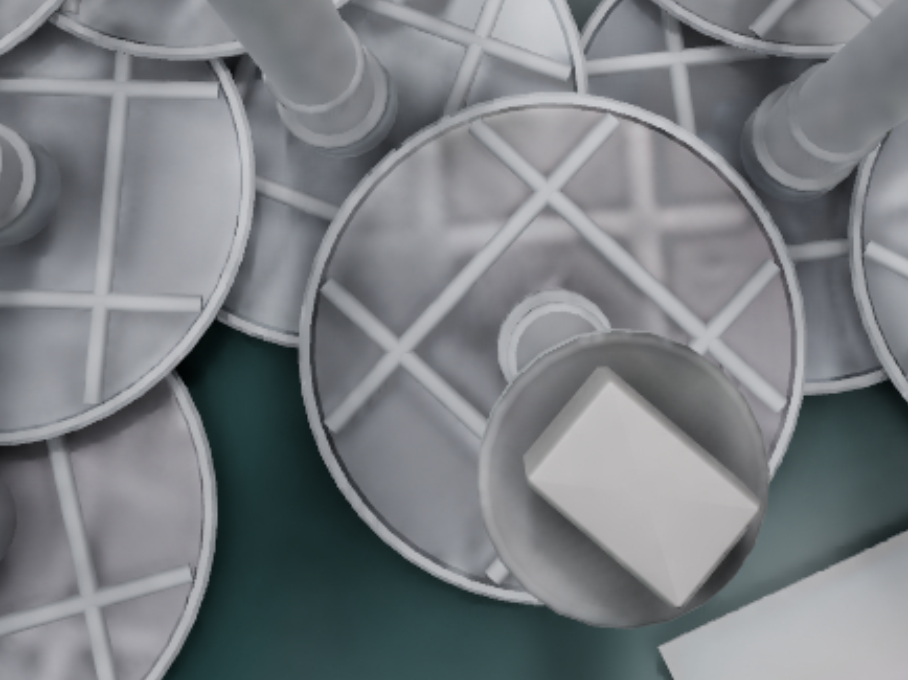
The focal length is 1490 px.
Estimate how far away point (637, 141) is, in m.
0.288
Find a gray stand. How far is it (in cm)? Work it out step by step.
Location: (457, 331)
Edge pixels: (483, 594), (623, 102)
Size in pixels = √((623 − 483)² + (594 − 102)²) = 512 px
Physical size ≈ 9.7 cm
Distance = focal length × physical size / size in pixels = 1490 × 9.7 / 512 = 28.2 cm
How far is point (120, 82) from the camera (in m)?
0.290
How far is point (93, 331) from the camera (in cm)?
28.0
